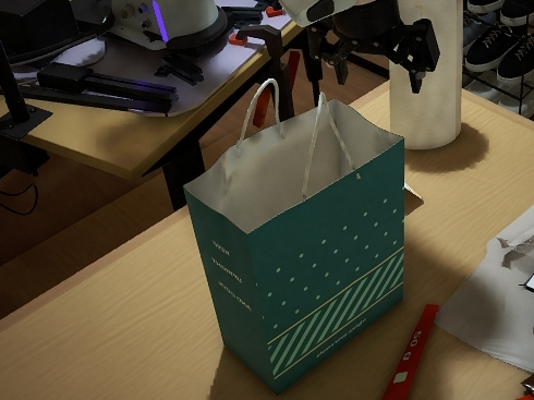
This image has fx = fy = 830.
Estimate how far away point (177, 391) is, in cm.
98.9
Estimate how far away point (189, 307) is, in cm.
109.0
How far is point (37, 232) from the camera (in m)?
2.394
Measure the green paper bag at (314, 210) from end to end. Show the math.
Physical span ≈ 29.3 cm
Edge pixels: (215, 313), (390, 132)
Span in the image = √((390 - 215)² + (313 - 132)²) = 252 px
